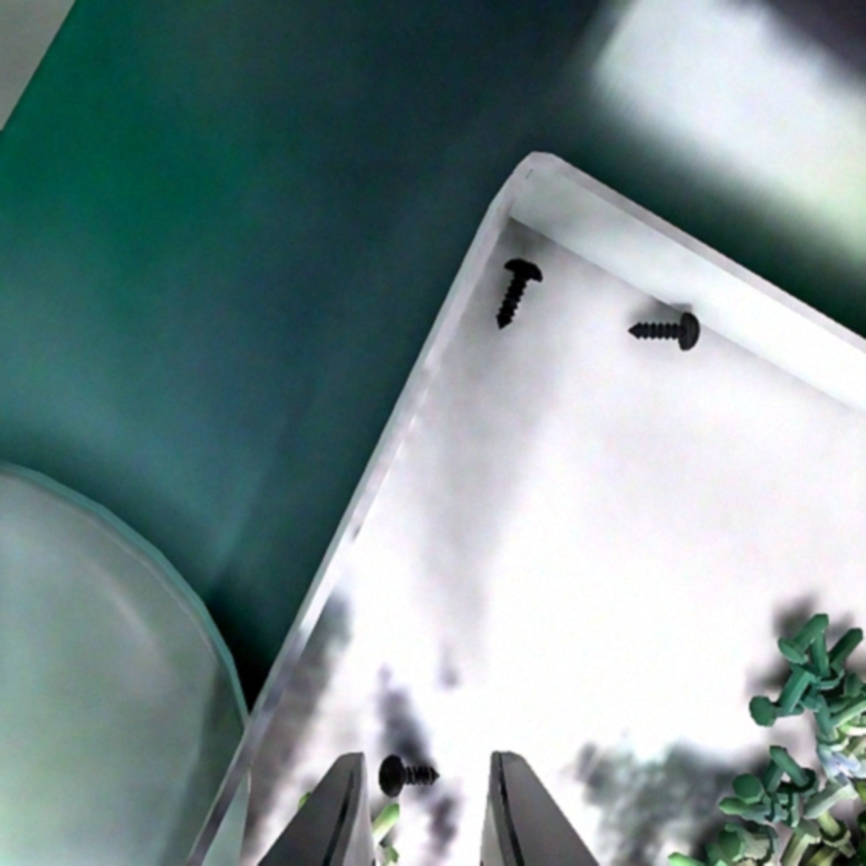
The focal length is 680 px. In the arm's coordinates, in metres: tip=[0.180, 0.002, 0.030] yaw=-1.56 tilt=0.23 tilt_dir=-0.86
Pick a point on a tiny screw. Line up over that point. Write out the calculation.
Tiny screw: pixel (389, 783)
Going straight down, the gripper lands at: (409, 743)
Offset right in the image ≈ -0.004 m
Offset up in the image ≈ -0.003 m
Image right, in the arm's axes = (cos(yaw), sin(yaw)) = (cos(-1.56), sin(-1.56)) = (0.011, -1.000)
Image up, in the arm's axes = (-sin(yaw), cos(yaw)) = (1.000, 0.011)
Move = offset right · image right + offset up · image up = -0.004 · (0.011, -1.000) + (-0.003) · (1.000, 0.011) = (-0.003, 0.004) m
Goal = tip + move = (0.180, 0.002) + (-0.003, 0.004) = (0.177, 0.006) m
Length of the move = √((-0.003)² + 0.004²) = 0.005 m
Lined up to begin with (within 0.02 m)? 0.005 < 0.02, so yes
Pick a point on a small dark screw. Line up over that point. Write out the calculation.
Small dark screw: pixel (674, 332)
Going straight down, the gripper lands at: (409, 743)
Offset right in the image ≈ 0.038 m
Offset up in the image ≈ 0.060 m
Image right, in the arm's axes = (cos(yaw), sin(yaw)) = (cos(-1.56), sin(-1.56)) = (0.011, -1.000)
Image up, in the arm's axes = (-sin(yaw), cos(yaw)) = (1.000, 0.011)
Move = offset right · image right + offset up · image up = 0.038 · (0.011, -1.000) + 0.060 · (1.000, 0.011) = (0.060, -0.037) m
Goal = tip + move = (0.180, 0.002) + (0.060, -0.037) = (0.240, -0.035) m
Length of the move = √(0.060² + (-0.037)²) = 0.070 m
Lined up to begin with (within 0.02 m)? 0.070 ≥ 0.02, so no
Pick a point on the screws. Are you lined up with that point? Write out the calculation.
Screws: pixel (839, 712)
Going straight down, the gripper lands at: (409, 743)
Offset right in the image ≈ 0.069 m
Offset up in the image ≈ -0.002 m
Image right, in the arm's axes = (cos(yaw), sin(yaw)) = (cos(-1.56), sin(-1.56)) = (0.011, -1.000)
Image up, in the arm's axes = (-sin(yaw), cos(yaw)) = (1.000, 0.011)
Move = offset right · image right + offset up · image up = 0.069 · (0.011, -1.000) + (-0.002) · (1.000, 0.011) = (-0.001, -0.069) m
Goal = tip + move = (0.180, 0.002) + (-0.001, -0.069) = (0.179, -0.067) m
Length of the move = √((-0.001)² + (-0.069)²) = 0.069 m
Lined up (within 0.02 m)? 0.069 ≥ 0.02, so no
